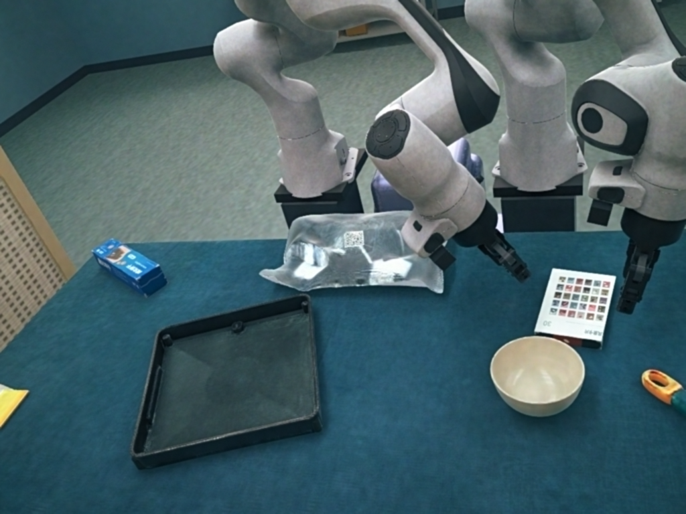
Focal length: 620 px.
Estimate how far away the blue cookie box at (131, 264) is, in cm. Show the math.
Real span ≈ 7.4 cm
Edges: (120, 281), (139, 253)
Span in pixels = √((139 − 120)² + (281 − 253)²) = 34 px
Depth = focal length × real span ÷ span in pixels = 620 × 7.4 ÷ 34 = 134.9 cm
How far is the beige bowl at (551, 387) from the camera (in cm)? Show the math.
Real span ≈ 12.0 cm
Edges: (491, 360), (580, 390)
Span in pixels = √((580 − 491)² + (390 − 360)²) = 94 px
Depth = focal length × real span ÷ span in pixels = 620 × 12.0 ÷ 94 = 79.1 cm
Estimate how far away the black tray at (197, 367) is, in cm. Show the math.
Real span ≈ 28.0 cm
Edges: (142, 399), (316, 361)
Span in pixels = √((316 − 142)² + (399 − 361)²) = 178 px
Depth = focal length × real span ÷ span in pixels = 620 × 28.0 ÷ 178 = 97.5 cm
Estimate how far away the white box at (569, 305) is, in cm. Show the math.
Real span ≈ 9.5 cm
Edges: (543, 300), (607, 313)
Span in pixels = √((607 − 543)² + (313 − 300)²) = 65 px
Depth = focal length × real span ÷ span in pixels = 620 × 9.5 ÷ 65 = 90.6 cm
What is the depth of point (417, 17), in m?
0.82
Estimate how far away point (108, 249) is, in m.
1.36
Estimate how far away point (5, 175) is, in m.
1.36
